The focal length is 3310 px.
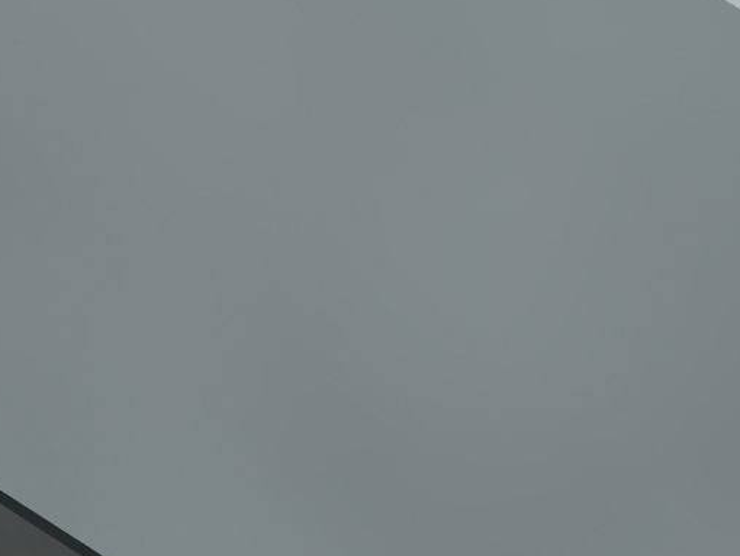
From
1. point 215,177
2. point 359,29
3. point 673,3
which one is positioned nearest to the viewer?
point 673,3

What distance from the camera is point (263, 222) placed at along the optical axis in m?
1.037

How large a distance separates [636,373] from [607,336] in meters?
0.015

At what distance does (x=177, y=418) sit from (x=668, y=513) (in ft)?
0.590

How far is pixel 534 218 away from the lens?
0.981 meters

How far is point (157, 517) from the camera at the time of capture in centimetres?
115.6

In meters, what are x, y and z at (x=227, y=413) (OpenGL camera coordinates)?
(-0.048, -0.045, -1.103)

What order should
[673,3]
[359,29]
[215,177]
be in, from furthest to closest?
[215,177]
[359,29]
[673,3]

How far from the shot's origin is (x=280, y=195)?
1.026 metres

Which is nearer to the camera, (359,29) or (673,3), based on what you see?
(673,3)

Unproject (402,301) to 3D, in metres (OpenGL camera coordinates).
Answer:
(0.010, -0.007, -1.030)

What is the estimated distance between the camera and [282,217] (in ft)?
3.384

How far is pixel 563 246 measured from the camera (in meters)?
0.983

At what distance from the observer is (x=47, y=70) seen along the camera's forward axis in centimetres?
104.0

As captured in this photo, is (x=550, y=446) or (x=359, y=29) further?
(x=550, y=446)

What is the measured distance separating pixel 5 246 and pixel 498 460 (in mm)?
183

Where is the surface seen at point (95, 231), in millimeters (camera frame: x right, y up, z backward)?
(-89, 15, -1077)

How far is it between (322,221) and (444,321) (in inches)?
1.92

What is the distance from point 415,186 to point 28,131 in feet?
0.463

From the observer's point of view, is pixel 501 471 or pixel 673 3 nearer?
pixel 673 3

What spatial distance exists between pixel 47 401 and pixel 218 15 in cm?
20.7

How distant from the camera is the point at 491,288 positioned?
100.8cm

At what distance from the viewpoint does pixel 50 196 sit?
3.532ft
